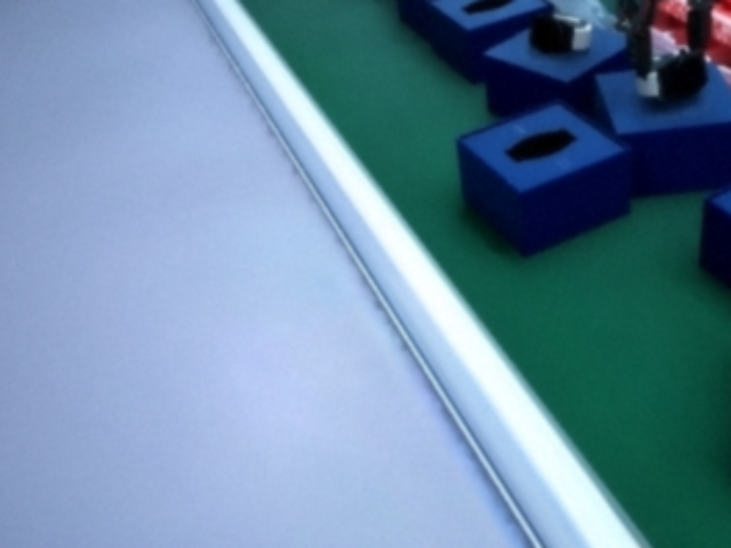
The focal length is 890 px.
proximity winner point (209,176) vs the blue box located at (571,180) = the blue box located at (571,180)
estimated depth of point (598,202) = 81.4 centimeters
farther from viewpoint the watch located at (668,79) vs point (717,507) = the watch located at (668,79)
foreground pick, point (167,147) vs point (659,530) = point (659,530)
point (536,66) distance to camera = 94.5 centimeters
